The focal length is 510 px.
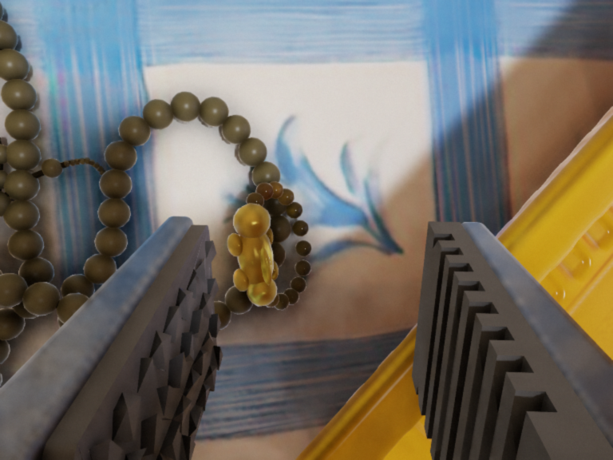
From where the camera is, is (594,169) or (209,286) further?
(594,169)

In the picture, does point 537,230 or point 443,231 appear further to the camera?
point 537,230

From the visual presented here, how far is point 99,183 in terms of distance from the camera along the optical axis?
0.142 m

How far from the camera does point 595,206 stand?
105 mm

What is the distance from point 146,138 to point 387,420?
3.92 inches

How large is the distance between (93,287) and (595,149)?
130 mm

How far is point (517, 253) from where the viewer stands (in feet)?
0.333

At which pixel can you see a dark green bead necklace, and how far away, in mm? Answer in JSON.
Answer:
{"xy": [17, 216], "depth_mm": 135}

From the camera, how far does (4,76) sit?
136 mm

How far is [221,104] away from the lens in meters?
0.147

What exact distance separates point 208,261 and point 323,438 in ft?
0.164

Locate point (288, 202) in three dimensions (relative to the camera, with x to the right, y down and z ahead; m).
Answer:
(-0.005, -0.008, 0.148)

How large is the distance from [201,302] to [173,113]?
0.321 feet

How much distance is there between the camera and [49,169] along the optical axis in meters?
0.137

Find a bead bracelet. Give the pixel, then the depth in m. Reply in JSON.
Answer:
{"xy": [244, 247], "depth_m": 0.139}

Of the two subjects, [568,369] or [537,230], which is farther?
[537,230]

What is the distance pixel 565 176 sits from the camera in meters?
0.105

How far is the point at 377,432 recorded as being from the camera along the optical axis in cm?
9.6

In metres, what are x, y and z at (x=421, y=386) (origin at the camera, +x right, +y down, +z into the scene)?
(0.015, 0.020, 0.066)
